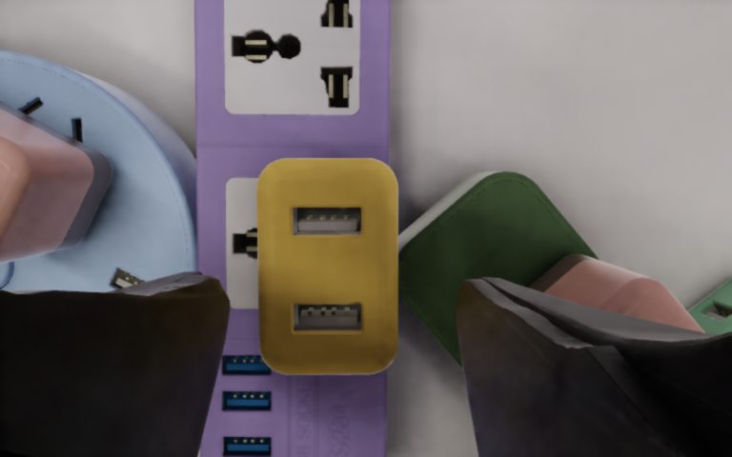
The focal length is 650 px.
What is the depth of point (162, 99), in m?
0.195
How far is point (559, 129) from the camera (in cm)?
19.6
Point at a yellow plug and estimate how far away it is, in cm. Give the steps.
Pixel: (344, 280)
Endpoints: (327, 158), (327, 374)
Span in pixels = 374 − 158 = 216 px
Real span ≈ 4.1 cm
Depth = focal length × real span / span in pixels = 650 × 4.1 / 216 = 12.3 cm
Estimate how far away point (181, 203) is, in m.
0.167
